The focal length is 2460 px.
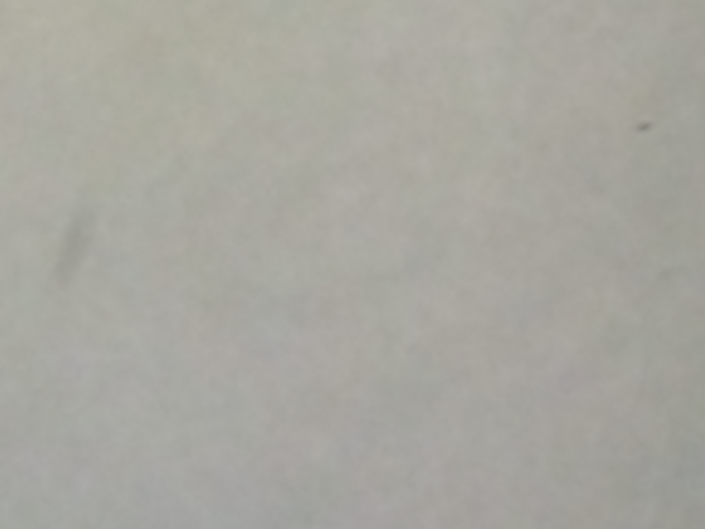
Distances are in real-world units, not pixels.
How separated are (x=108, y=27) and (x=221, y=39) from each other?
0.017m

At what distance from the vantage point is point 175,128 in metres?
0.322

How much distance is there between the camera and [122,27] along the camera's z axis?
1.012 ft

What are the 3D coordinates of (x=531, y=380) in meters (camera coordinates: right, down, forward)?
(0.028, 0.018, 0.385)

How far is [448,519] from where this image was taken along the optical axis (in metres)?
0.396

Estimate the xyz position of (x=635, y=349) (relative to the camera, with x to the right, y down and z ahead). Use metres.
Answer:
(0.044, 0.013, 0.392)

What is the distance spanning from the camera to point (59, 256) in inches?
12.85

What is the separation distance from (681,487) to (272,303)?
3.99 inches

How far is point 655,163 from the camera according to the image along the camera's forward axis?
1.208 feet

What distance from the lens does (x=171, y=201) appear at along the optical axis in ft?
1.081

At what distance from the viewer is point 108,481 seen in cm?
35.6

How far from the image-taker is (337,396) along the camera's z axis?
1.204 ft

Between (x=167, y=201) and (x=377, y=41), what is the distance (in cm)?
3.5

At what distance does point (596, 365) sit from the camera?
1.280ft

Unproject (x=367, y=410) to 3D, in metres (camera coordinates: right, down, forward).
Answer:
(0.002, 0.022, 0.372)
